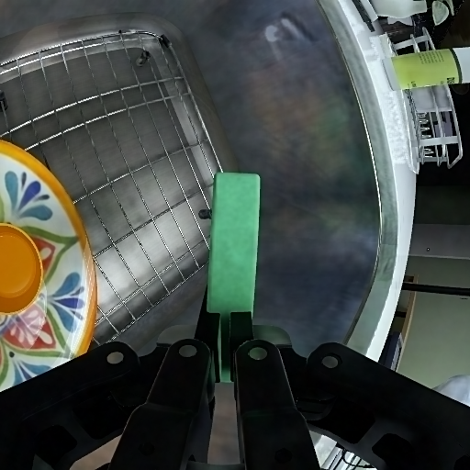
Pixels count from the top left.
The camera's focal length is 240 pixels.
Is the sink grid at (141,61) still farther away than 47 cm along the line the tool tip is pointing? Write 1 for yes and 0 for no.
0
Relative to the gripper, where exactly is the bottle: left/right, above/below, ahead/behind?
right: 31.6 cm, up: 25.1 cm and forward: 17.9 cm
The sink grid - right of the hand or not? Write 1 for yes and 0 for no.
0
